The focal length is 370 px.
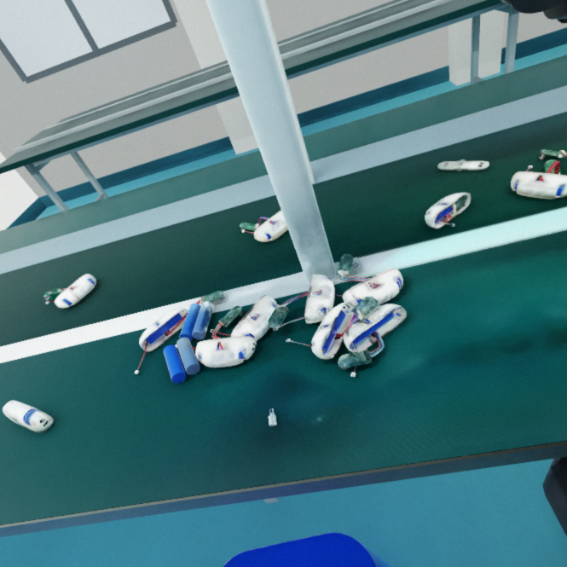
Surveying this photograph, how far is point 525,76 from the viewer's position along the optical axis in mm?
1002

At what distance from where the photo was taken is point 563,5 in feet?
1.144

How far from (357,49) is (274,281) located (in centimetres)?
179.3

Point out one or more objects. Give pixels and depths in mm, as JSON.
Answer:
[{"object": "grey strut", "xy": [283, 162], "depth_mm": 493}, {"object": "white shell", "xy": [454, 202], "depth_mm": 636}, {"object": "white strip", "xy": [565, 222], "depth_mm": 551}]

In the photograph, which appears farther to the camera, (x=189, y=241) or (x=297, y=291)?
(x=189, y=241)

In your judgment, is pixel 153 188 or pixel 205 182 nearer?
pixel 205 182

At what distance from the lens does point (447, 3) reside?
6.582 ft

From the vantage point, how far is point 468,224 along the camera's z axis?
616 mm

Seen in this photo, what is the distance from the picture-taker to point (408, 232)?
650 millimetres

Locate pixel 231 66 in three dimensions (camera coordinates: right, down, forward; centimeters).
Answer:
(-5.8, -24.2, 42.6)

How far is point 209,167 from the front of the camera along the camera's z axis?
4.021 ft

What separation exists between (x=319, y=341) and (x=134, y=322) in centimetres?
39.7

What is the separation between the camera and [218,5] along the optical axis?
0.389 m

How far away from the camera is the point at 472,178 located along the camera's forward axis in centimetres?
71.3

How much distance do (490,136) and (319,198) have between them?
0.402 metres

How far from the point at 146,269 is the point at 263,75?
1.789ft

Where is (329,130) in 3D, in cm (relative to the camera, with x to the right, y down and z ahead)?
(14.3, -46.7, 114.3)
